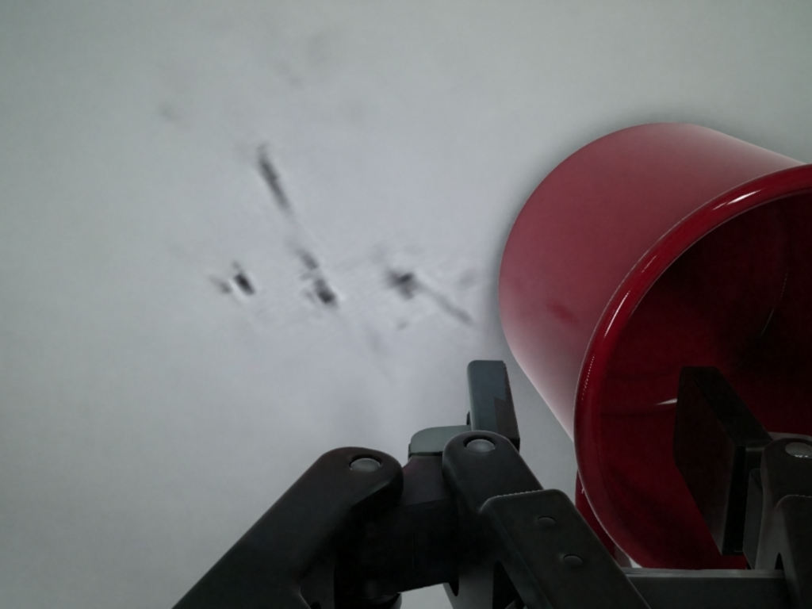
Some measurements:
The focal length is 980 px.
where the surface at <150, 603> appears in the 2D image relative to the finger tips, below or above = below
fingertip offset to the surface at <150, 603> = 117 millimeters left, 94 millimeters down and 61 millimeters forward
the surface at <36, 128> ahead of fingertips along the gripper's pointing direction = 57 millimeters
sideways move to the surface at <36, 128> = 132 millimeters left
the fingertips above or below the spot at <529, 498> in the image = above
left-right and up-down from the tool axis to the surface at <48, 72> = 128 millimeters left and 63 millimeters up
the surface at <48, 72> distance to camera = 242 millimeters
